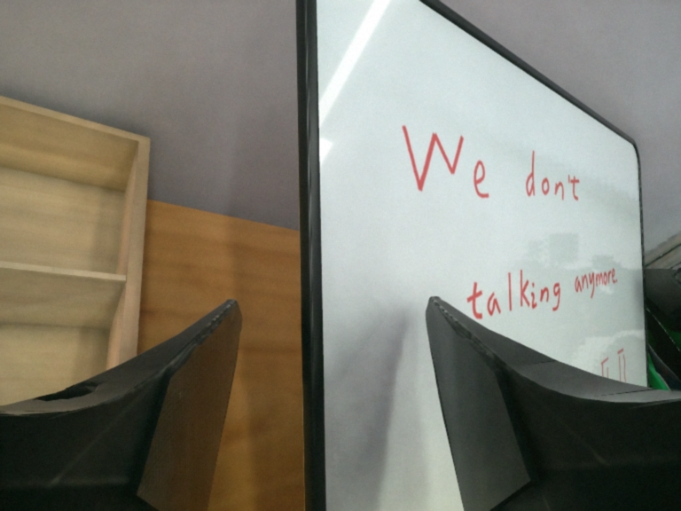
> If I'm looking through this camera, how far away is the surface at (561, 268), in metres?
0.269
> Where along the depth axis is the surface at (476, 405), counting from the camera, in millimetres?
101
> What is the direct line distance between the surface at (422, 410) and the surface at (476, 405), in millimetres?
70
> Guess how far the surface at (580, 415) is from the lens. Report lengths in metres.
0.063
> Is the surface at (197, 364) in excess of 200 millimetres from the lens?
nope
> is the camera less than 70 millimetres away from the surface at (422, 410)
nope
